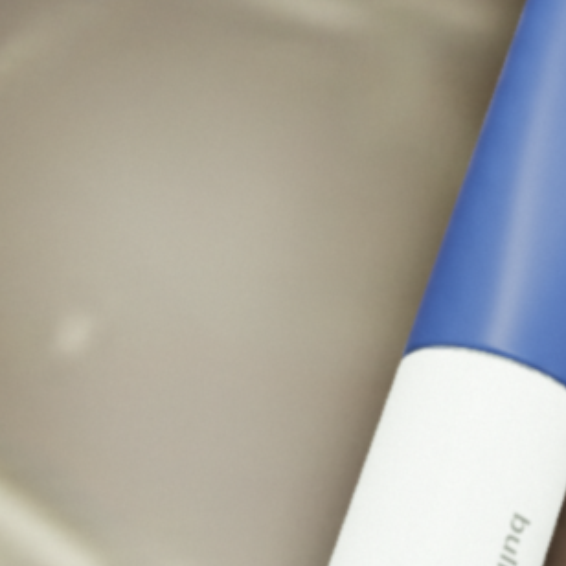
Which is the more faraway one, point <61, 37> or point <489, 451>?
point <61, 37>
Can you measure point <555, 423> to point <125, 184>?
~0.046 m
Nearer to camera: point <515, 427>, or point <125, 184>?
point <515, 427>
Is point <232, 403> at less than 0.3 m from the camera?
yep
